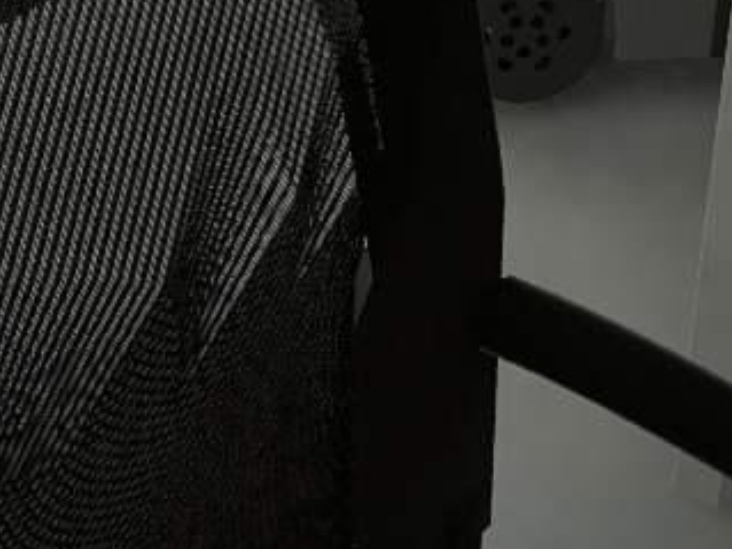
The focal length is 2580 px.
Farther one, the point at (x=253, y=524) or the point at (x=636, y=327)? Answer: The point at (x=636, y=327).
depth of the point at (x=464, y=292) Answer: Approx. 1.08 m.
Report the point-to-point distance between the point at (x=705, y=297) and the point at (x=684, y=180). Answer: Approx. 0.44 m.
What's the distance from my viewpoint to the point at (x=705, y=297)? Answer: Approx. 1.75 m.
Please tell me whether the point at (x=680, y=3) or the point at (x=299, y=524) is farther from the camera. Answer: The point at (x=680, y=3).
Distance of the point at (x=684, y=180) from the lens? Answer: Approx. 2.18 m.
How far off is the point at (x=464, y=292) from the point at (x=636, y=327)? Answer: Approx. 0.95 m.
